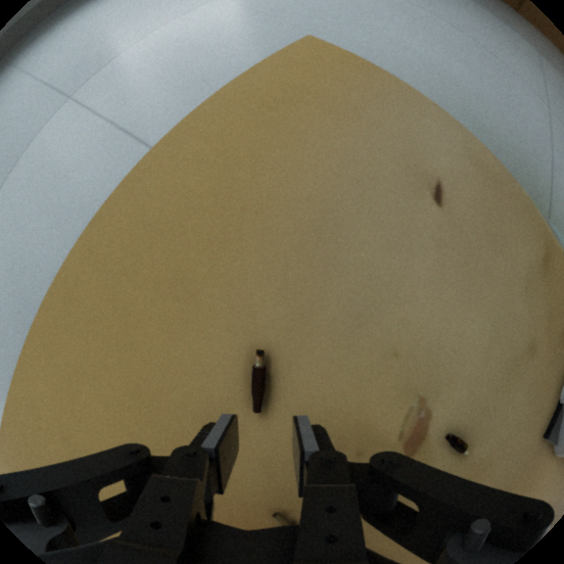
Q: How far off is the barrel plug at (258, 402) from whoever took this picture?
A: 15.2 centimeters
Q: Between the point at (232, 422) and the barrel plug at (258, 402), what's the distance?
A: 5.7 centimeters
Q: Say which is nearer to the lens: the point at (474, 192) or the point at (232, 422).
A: the point at (232, 422)
